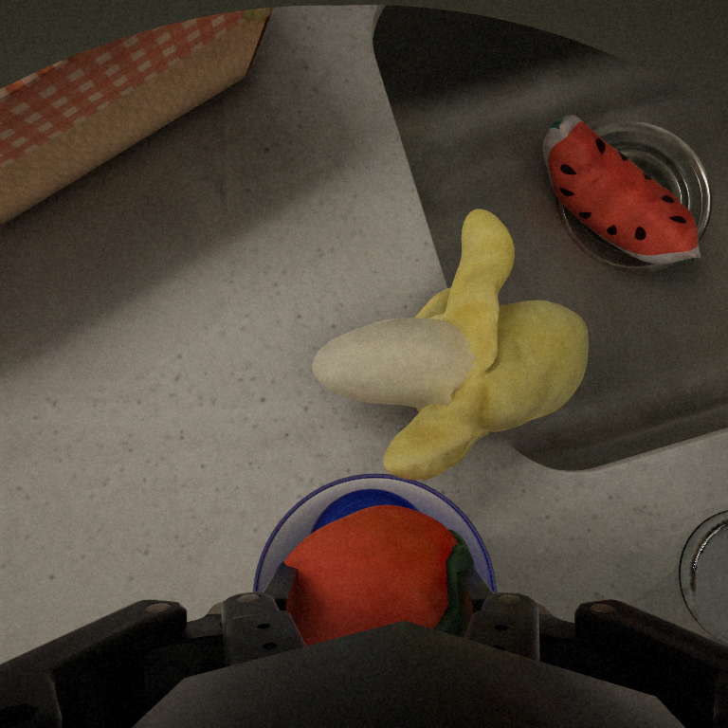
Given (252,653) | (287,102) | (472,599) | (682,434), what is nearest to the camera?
(252,653)

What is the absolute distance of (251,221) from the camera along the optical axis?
275 mm

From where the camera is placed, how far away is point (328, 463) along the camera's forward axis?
0.263 metres

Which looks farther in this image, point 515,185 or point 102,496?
point 515,185

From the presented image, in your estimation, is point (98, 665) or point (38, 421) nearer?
point (98, 665)

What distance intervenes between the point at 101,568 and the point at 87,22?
284 millimetres

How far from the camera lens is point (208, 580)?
257 millimetres

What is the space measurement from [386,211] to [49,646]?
8.80 inches

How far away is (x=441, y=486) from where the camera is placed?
0.860 feet

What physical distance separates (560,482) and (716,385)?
221 mm

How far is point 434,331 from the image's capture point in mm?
212

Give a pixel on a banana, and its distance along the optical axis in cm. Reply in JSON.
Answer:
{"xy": [444, 351], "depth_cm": 20.7}

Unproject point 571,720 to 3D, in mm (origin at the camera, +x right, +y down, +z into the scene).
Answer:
(13, 22, 35)

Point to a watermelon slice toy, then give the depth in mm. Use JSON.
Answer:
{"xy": [579, 164], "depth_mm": 396}

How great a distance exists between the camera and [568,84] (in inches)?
17.14

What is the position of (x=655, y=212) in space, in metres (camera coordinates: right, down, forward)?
(0.196, -0.102, 0.388)

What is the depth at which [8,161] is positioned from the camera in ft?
0.719

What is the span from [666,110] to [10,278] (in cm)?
46.1

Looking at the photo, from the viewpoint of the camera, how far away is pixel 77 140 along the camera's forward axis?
237 mm
